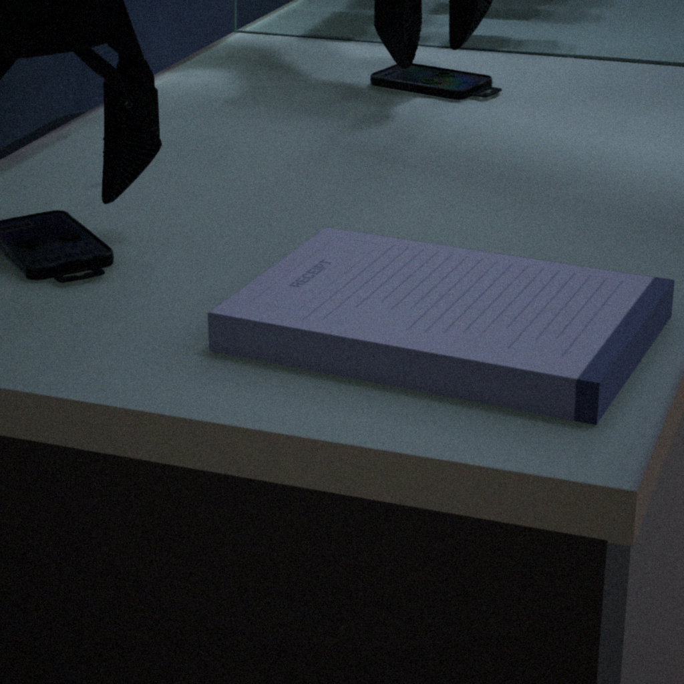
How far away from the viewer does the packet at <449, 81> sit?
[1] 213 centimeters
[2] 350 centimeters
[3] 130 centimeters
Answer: 3
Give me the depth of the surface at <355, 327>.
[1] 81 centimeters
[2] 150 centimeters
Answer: 1
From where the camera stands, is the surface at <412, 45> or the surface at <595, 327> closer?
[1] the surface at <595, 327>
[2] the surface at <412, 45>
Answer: 1
